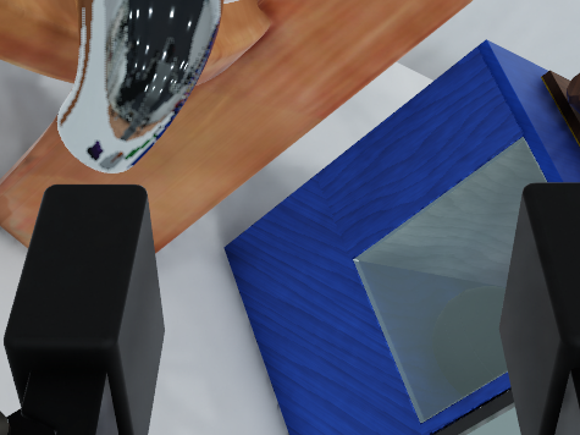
Depth ordering question: point column 296, row 378 in front of point column 156, row 153 relative to the camera? Write 1 for yes and 0 for no.
Answer: 0
Which one is closer to the lens, point column 438, row 98 or point column 72, row 53, in this image?
Answer: Point column 72, row 53.
Report the depth value at point column 537, row 71.
Answer: 0.328 metres.
How far off is point column 346, row 229 from whoever took this picture?
Answer: 0.334 metres.
